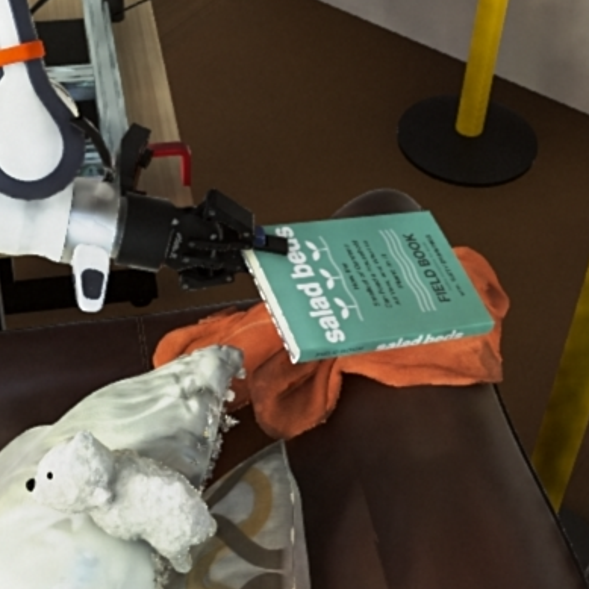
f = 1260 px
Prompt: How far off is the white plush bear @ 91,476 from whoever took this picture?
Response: 1.19 m

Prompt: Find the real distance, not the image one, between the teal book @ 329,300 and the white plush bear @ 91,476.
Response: 0.29 m

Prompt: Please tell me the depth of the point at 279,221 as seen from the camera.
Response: 2.81 m

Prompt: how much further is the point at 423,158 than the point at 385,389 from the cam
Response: 1.55 m

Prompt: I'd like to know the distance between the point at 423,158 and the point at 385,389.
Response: 1.62 m

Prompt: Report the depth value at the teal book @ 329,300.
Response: 1.29 m

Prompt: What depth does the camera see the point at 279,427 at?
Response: 1.40 m

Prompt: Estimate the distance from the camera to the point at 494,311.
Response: 1.51 m

